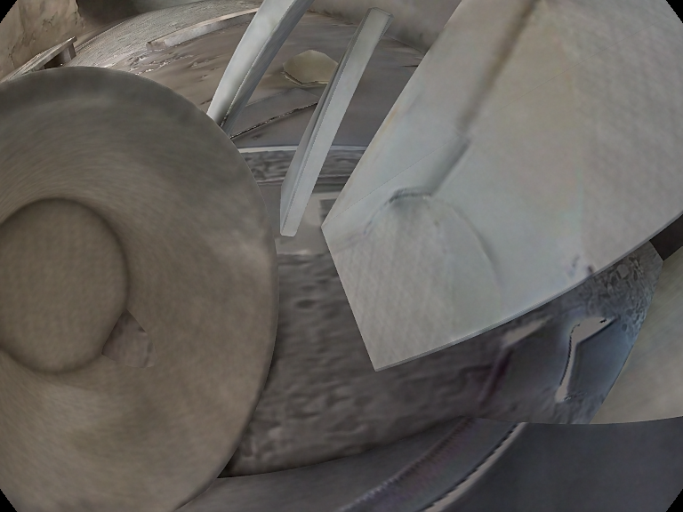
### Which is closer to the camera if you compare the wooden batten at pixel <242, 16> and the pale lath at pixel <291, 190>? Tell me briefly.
The pale lath, it seems.

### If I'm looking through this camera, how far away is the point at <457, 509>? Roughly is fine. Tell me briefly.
9 centimetres, roughly.

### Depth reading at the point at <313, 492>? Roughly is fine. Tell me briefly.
The camera is 13 centimetres from the point at <313, 492>.

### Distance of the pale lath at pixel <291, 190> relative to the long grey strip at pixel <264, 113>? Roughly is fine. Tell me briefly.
I'd say 22 centimetres.

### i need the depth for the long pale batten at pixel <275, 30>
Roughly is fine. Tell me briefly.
Roughly 13 centimetres.

